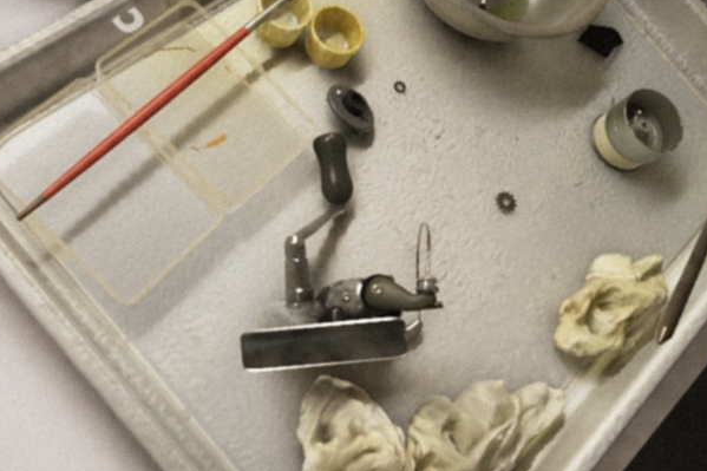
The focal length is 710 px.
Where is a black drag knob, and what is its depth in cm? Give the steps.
Location: (355, 110)
Edges: (331, 87), (371, 127)
Size in pixels = sqrt((371 - 331)^2 + (127 - 87)^2) = 57 px
Actual size ≈ 3.0 cm
Distance from the camera = focal length * actual size / size in pixels = 710 * 3.0 / 57 = 37.4 cm
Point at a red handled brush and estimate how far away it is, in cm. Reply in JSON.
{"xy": [174, 87], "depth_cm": 33.5}
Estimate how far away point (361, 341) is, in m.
0.253
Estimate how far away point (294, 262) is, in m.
0.320
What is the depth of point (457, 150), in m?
0.402
